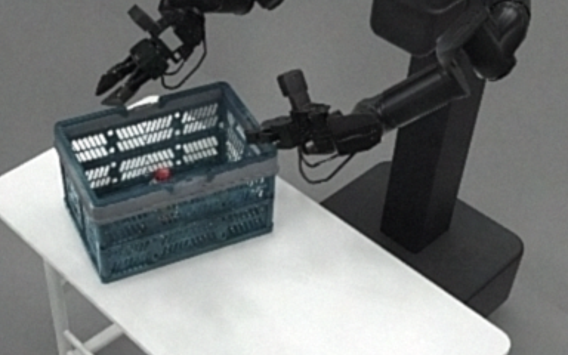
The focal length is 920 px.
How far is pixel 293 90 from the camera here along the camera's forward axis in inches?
72.47

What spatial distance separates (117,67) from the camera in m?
2.103

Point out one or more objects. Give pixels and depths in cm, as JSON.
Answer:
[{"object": "dark teal crate", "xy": [139, 237], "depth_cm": 201.4}]

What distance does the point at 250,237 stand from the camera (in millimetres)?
2189

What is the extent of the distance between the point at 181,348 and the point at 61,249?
0.407 metres

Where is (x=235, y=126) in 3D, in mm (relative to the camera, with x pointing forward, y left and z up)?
(2243, 117, 124)

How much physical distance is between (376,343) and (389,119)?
0.520 meters

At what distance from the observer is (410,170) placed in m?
2.672

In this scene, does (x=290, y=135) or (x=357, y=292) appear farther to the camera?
(x=357, y=292)

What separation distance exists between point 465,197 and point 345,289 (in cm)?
150.8

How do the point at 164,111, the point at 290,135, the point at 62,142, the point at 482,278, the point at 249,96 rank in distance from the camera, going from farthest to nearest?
the point at 249,96
the point at 482,278
the point at 164,111
the point at 62,142
the point at 290,135

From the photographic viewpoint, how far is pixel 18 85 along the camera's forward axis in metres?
3.866

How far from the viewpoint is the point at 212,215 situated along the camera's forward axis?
2080 mm

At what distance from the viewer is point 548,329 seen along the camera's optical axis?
3.043m

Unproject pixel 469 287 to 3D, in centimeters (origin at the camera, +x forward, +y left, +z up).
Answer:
(274.2, -54.5, -32.4)

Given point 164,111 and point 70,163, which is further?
point 164,111

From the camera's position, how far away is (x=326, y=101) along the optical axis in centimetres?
389.0

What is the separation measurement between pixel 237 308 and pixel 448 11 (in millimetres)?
835
